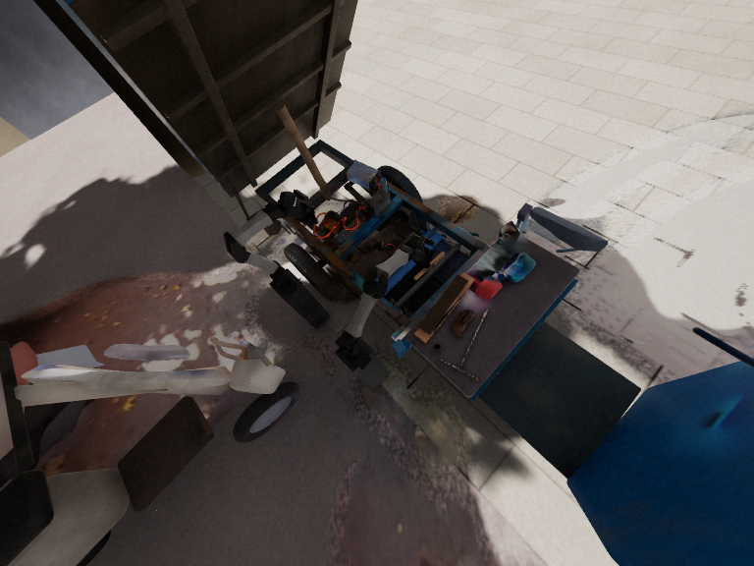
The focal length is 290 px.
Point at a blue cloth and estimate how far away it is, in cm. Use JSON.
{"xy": [513, 271], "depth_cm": 125.0}
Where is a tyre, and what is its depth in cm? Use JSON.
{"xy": [308, 272], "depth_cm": 180.8}
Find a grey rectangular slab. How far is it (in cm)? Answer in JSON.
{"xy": [492, 345], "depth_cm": 117.4}
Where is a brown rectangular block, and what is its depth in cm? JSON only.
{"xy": [448, 297], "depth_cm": 126.7}
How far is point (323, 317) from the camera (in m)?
2.073
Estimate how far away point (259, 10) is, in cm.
92.3
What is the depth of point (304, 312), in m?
1.875
